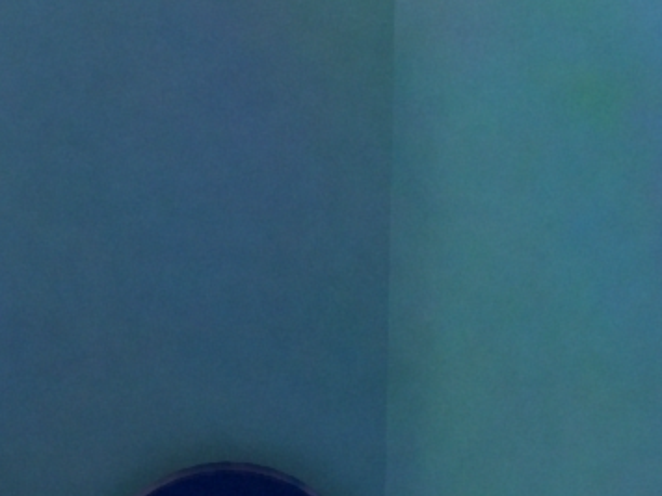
- the surface at (x=134, y=357) camera depth: 198 mm.
- camera range to the surface at (x=224, y=238): 196 mm.
- the surface at (x=4, y=433) camera range: 198 mm.
- the surface at (x=274, y=405) distance from viewpoint: 201 mm.
- camera-to-surface at (x=309, y=190) distance: 196 mm.
- depth of the surface at (x=0, y=348): 196 mm.
